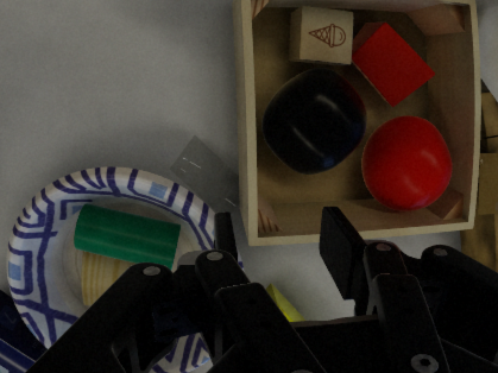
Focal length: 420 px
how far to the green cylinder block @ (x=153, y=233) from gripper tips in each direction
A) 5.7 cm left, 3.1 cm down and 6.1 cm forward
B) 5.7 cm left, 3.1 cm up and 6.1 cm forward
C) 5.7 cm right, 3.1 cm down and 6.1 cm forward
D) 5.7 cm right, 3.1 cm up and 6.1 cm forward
A
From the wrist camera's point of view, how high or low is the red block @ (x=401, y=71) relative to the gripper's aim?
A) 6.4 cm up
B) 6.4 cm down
A
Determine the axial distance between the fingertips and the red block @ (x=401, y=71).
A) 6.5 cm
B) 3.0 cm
A
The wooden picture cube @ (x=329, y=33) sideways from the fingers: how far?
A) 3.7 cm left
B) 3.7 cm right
B
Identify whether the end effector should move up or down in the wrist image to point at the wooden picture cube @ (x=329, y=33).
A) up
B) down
A
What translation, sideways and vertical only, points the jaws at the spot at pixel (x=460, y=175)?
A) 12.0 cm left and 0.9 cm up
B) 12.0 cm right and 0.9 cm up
B
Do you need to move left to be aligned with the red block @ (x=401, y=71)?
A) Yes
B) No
B
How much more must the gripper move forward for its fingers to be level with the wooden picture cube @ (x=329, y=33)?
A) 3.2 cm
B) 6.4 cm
B
